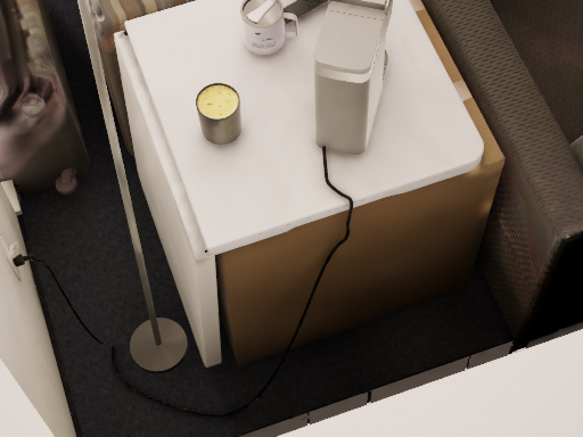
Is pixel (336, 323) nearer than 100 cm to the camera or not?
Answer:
No.
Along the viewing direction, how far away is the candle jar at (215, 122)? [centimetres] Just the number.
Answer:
220
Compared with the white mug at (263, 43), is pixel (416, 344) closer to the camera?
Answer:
No.
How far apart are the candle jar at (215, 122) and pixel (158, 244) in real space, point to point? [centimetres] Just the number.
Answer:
81
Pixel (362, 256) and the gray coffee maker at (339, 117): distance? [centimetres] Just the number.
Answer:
43
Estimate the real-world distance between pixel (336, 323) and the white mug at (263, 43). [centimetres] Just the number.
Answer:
77
